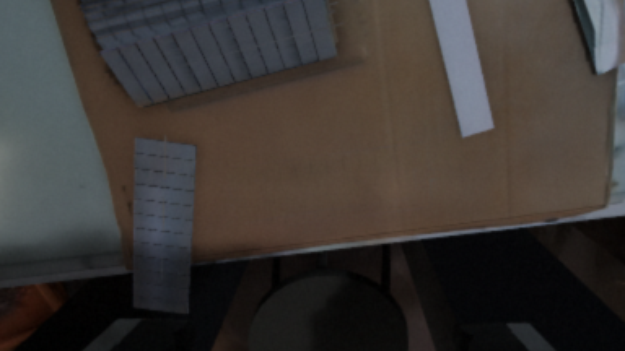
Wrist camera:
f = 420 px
(1) What distance separates the point at column 165, row 213 from the camera?
Solution: Roughly 11.5 inches from the viewpoint.
(2) What's the z-distance of the point at column 506, row 254 from the camera?
Solution: 19.5 inches.
(3) What's the z-distance of the point at column 124, row 142 from the camera?
Solution: Roughly 11.1 inches.
(4) Where along the depth axis is the point at column 306, row 304, counting from the camera?
Solution: 27.8 inches.
(5) The point at column 526, row 21 closer than the point at column 124, row 169?
Solution: yes
